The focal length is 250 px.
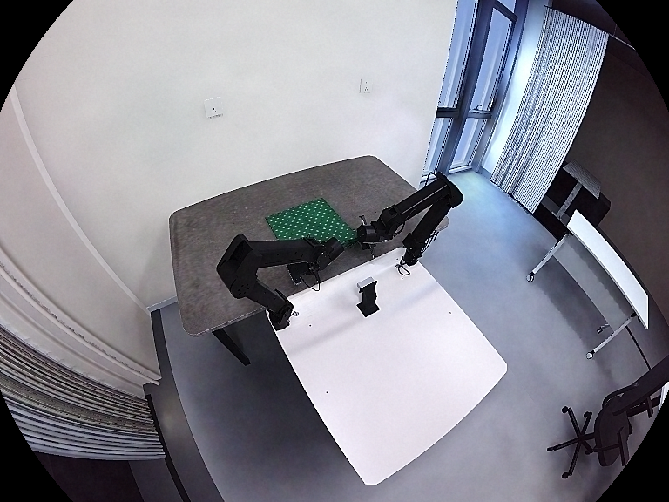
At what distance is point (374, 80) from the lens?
1240 millimetres

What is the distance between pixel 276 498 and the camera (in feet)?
2.861

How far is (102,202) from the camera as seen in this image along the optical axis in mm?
878

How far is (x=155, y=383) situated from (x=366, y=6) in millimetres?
2545

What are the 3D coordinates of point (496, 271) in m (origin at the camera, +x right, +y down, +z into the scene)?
(1.528, 0.194, 2.016)

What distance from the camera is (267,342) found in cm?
151.7

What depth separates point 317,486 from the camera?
94.8 cm

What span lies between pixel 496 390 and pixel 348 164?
1896 millimetres

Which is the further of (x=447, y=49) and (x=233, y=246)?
(x=447, y=49)

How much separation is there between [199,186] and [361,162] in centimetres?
102.1

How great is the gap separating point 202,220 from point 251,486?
4.979ft

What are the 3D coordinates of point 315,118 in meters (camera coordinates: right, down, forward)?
(-0.105, -0.742, 1.268)

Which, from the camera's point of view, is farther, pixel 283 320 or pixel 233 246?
pixel 283 320

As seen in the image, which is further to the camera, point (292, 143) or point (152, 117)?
point (292, 143)

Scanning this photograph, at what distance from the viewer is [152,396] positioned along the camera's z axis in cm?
114.4

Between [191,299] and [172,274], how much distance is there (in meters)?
0.809

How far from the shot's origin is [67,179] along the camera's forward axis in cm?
67.3

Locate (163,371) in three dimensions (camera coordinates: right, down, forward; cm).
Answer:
(-116.1, 81.8, 127.6)

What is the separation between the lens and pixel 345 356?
77.4 cm

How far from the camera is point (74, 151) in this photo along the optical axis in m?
0.627

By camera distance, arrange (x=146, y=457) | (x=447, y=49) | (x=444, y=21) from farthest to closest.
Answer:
(x=447, y=49)
(x=444, y=21)
(x=146, y=457)

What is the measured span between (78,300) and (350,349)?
1250 millimetres

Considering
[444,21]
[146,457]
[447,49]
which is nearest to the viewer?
[146,457]
